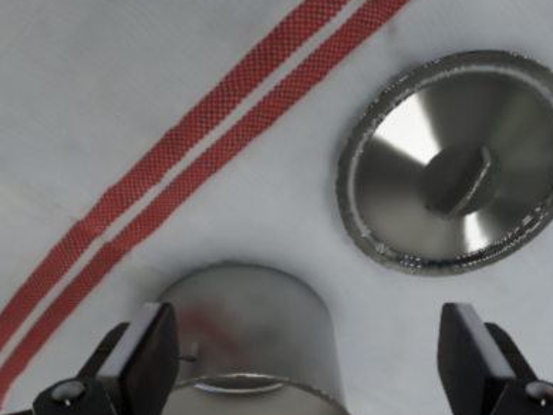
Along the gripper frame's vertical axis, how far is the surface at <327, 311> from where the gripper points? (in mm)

down by 43 mm

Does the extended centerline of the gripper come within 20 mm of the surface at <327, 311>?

no

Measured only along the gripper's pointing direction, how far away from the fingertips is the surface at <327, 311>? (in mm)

86 mm

